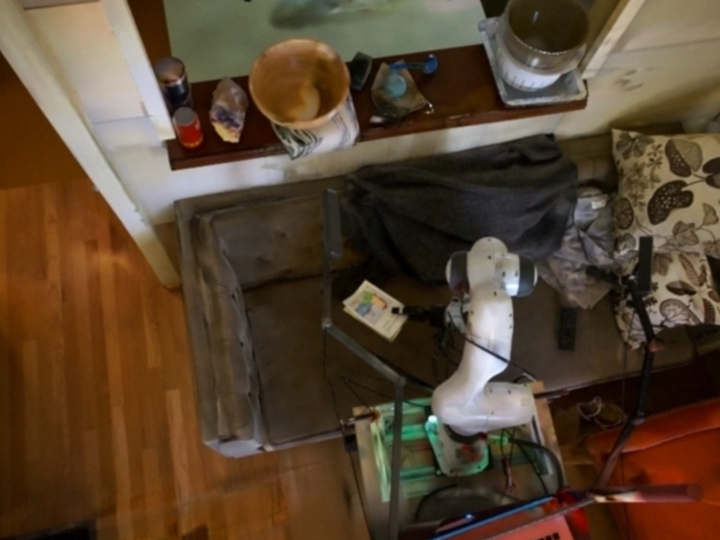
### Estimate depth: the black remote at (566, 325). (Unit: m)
Around 2.39 m

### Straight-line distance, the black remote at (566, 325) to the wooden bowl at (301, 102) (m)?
Around 1.24 m

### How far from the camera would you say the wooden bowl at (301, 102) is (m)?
Around 1.94 m

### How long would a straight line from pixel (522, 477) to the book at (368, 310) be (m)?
Around 0.70 m

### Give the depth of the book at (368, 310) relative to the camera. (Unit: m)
Around 2.17 m

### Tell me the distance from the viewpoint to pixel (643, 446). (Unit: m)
Around 2.10 m

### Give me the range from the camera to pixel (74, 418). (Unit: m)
Around 2.63 m

